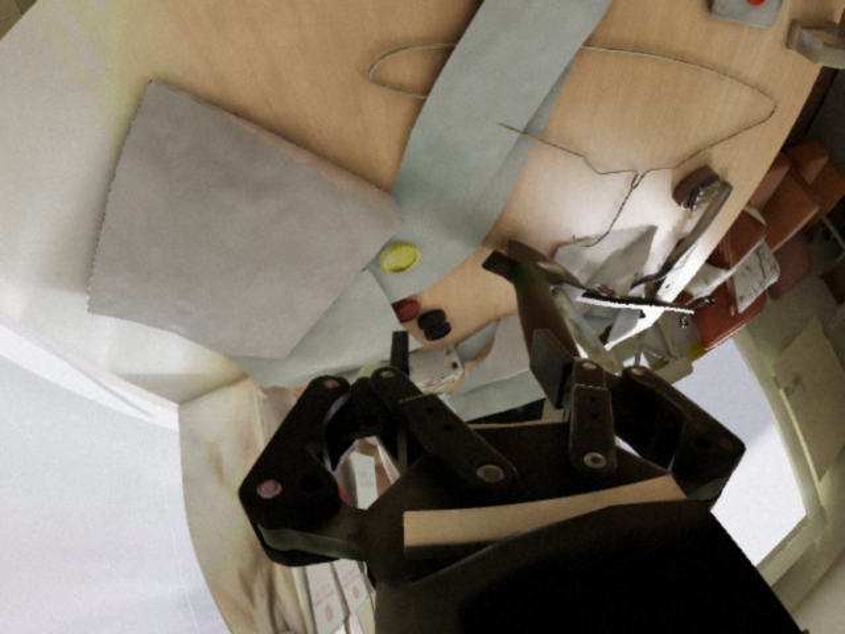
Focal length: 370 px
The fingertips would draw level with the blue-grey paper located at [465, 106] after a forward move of 2 inches.
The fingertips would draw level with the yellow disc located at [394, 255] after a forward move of 5 inches.
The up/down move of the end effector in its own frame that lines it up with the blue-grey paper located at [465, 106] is 5 inches up.
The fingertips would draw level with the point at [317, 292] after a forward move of 3 inches.
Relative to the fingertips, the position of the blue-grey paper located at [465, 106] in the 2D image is higher.
